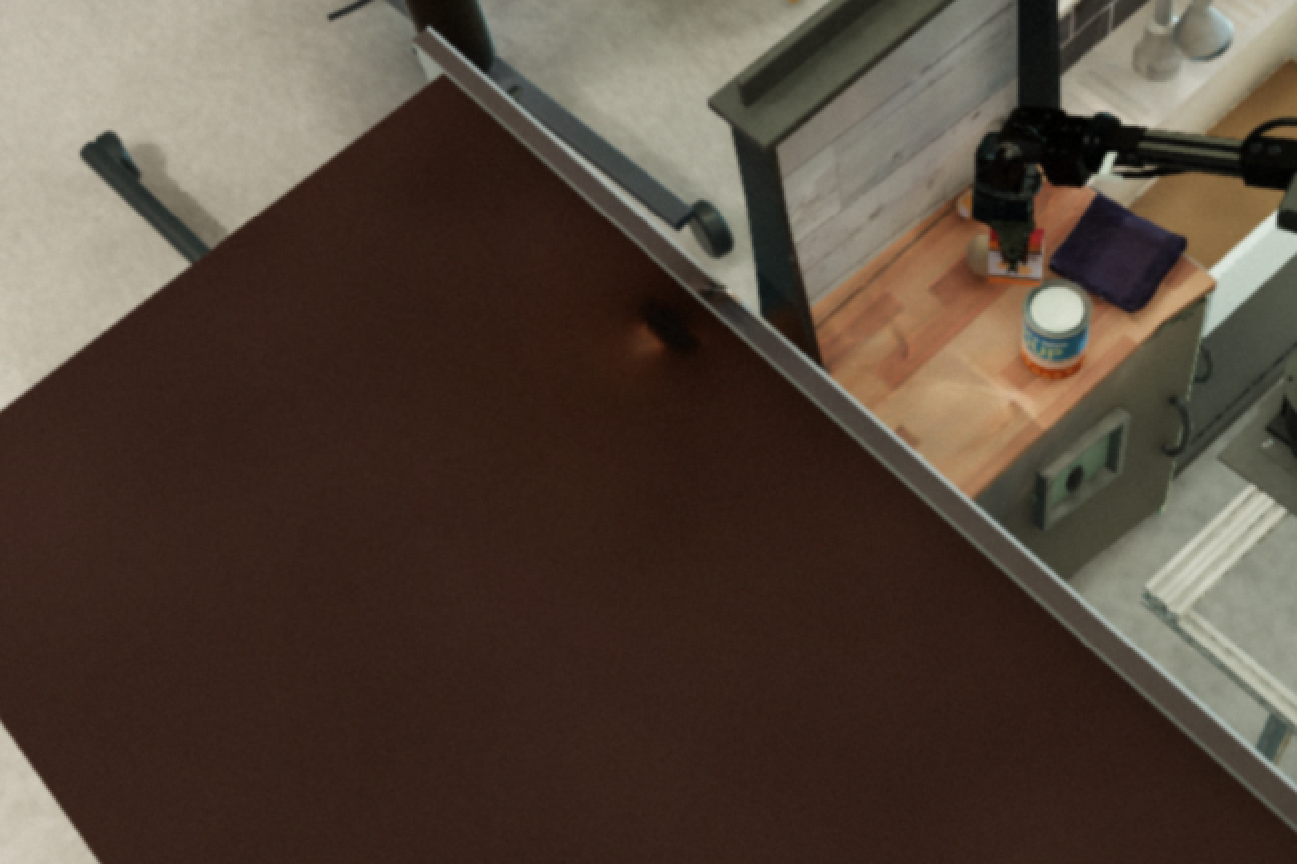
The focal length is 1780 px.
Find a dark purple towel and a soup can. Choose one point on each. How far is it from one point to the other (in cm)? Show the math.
Dark purple towel: at (1134, 254), depth ≈ 178.1 cm
Soup can: at (1054, 310), depth ≈ 168.1 cm
Difference across the image ≈ 11.8 cm
Depth difference = 178.1 - 168.1 = 10.0 cm
Total distance = sqrt(difference across the image^2 + depth difference^2) = sqrt(11.8^2 + 10.0^2) = 15.5 cm
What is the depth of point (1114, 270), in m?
1.776
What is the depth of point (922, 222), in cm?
184.5
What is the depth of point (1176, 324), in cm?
176.6
